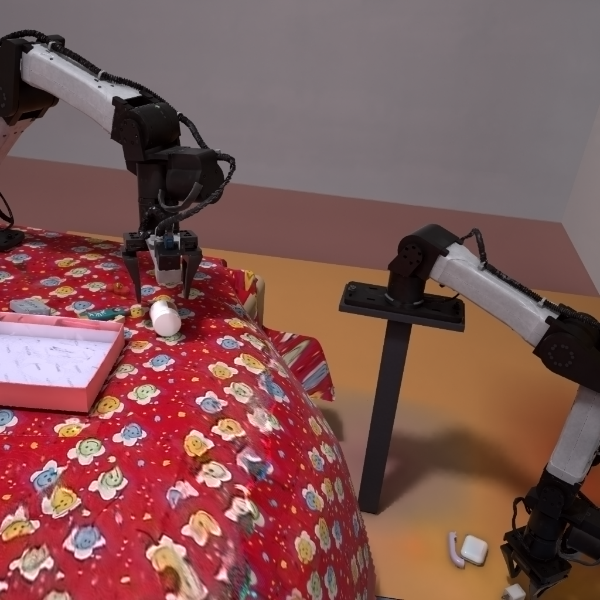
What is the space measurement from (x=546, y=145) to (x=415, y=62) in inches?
23.51

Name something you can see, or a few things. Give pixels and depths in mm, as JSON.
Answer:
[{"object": "white earbud case", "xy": [479, 549], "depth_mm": 1283}, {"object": "white jar", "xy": [167, 323], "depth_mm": 993}]

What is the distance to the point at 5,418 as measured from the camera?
0.810m

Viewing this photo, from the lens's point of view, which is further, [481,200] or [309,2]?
[481,200]

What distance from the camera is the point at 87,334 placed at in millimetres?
967

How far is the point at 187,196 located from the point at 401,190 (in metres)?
1.888

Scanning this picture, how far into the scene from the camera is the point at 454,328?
3.602 feet

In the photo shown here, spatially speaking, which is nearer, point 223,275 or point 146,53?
point 223,275

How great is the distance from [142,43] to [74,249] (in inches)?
58.82

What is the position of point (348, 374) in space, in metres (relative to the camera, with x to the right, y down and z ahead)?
(0.126, 0.193, 1.739)

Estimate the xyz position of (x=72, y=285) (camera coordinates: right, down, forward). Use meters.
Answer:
(-0.386, -0.024, 1.133)

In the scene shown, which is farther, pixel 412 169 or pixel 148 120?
pixel 412 169

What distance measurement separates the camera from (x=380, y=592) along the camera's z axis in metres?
1.213

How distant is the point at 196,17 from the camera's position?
7.939ft

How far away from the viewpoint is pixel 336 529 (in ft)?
2.805

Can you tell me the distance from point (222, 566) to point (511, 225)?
2.229 metres

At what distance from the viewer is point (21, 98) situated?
0.995 meters

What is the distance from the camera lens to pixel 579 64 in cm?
236.9
